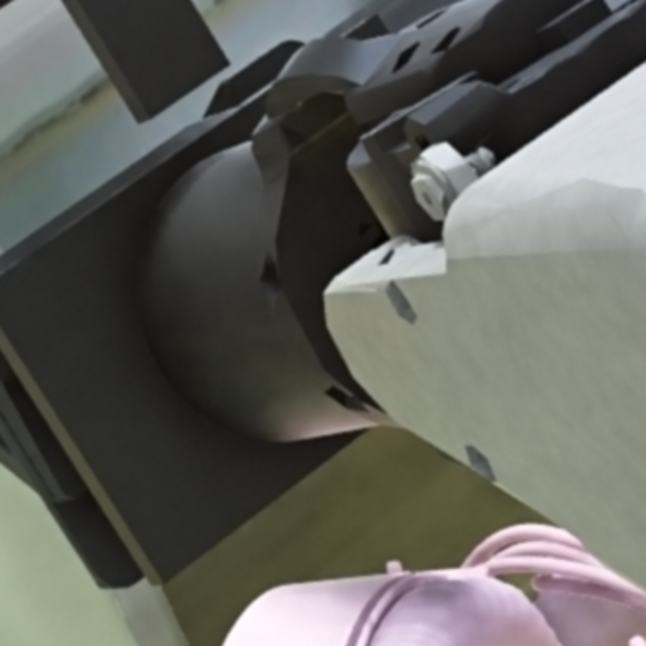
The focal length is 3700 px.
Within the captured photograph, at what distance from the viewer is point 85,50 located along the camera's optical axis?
119.3 cm

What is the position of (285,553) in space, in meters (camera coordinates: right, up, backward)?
(-0.010, -0.061, -0.977)

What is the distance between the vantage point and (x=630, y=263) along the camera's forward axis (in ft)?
1.59

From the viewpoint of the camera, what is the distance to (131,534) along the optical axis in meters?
0.69

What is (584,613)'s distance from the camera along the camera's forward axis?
33.42 inches

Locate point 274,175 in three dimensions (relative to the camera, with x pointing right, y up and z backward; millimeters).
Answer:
(-8, 25, -638)

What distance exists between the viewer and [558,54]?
1.872ft

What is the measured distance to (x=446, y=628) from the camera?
0.77 m

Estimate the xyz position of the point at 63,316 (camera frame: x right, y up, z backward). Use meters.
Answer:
(-0.048, 0.001, -0.685)

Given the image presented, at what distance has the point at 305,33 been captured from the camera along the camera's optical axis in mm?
1245

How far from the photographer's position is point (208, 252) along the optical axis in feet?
2.18

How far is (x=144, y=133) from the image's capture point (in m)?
1.21
